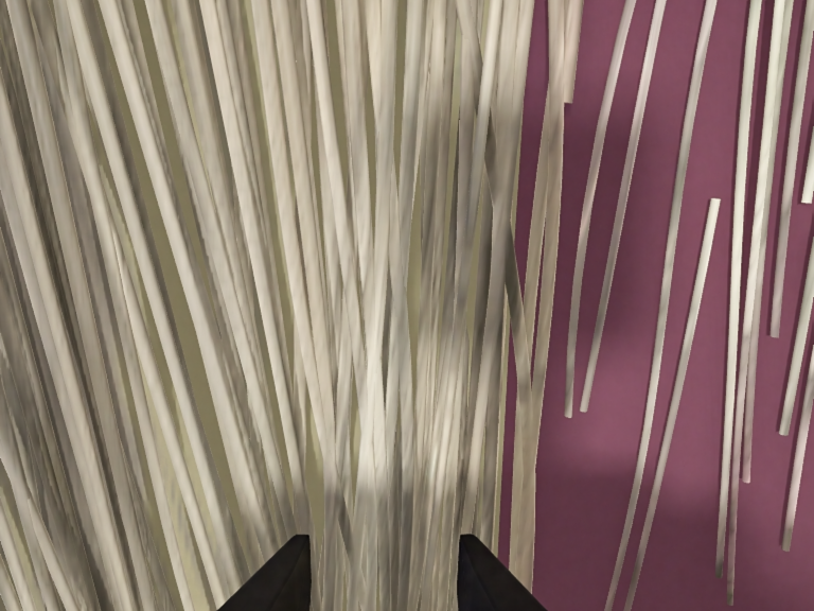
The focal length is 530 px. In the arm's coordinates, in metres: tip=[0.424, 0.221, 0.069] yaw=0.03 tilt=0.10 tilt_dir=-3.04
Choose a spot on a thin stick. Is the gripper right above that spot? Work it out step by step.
Thin stick: pixel (746, 71)
Spot straight below the gripper: (386, 545)
Error right in the image ≈ 0.059 m
Error up in the image ≈ 0.093 m
Image right, in the arm's axes = (cos(yaw), sin(yaw)) = (cos(0.03), sin(0.03)) = (1.000, 0.030)
Image up, in the arm's axes = (-sin(yaw), cos(yaw)) = (-0.030, 1.000)
Move = error right * image right + error up * image up = 0.059 * (1.000, 0.030) + 0.093 * (-0.030, 1.000) = (0.056, 0.095) m
New position = tip + move = (0.424, 0.221) + (0.056, 0.095) = (0.480, 0.316) m
Length of the move = sqrt(0.056^2 + 0.095^2) = 0.110 m
Lined up (within 0.02 m)? 0.110 >= 0.02, so no
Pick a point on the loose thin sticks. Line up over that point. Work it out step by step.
Loose thin sticks: pixel (673, 219)
Spot straight below the gripper: (386, 545)
Error right in the image ≈ 0.051 m
Error up in the image ≈ 0.067 m
Image right, in the arm's axes = (cos(yaw), sin(yaw)) = (cos(0.03), sin(0.03)) = (1.000, 0.030)
Image up, in the arm's axes = (-sin(yaw), cos(yaw)) = (-0.030, 1.000)
Move = error right * image right + error up * image up = 0.051 * (1.000, 0.030) + 0.067 * (-0.030, 1.000) = (0.049, 0.069) m
New position = tip + move = (0.424, 0.221) + (0.049, 0.069) = (0.473, 0.290) m
Length of the move = sqrt(0.049^2 + 0.069^2) = 0.085 m
Lined up to begin with (within 0.02 m)? 0.085 >= 0.02, so no
